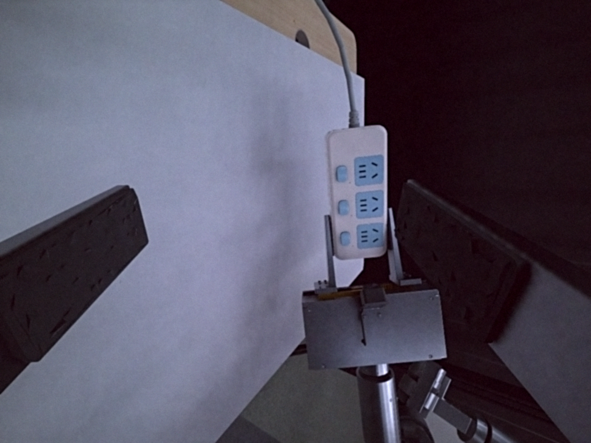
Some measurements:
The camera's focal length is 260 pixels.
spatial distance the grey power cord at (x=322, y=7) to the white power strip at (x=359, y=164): 17.6 centimeters
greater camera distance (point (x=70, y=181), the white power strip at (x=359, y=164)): the white power strip at (x=359, y=164)
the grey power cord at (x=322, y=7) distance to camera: 28.9 centimeters
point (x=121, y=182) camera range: 20.8 centimeters
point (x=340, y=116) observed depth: 53.2 centimeters
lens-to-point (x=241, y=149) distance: 31.3 centimeters
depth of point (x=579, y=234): 121.2 centimeters
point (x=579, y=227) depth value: 120.7 centimeters
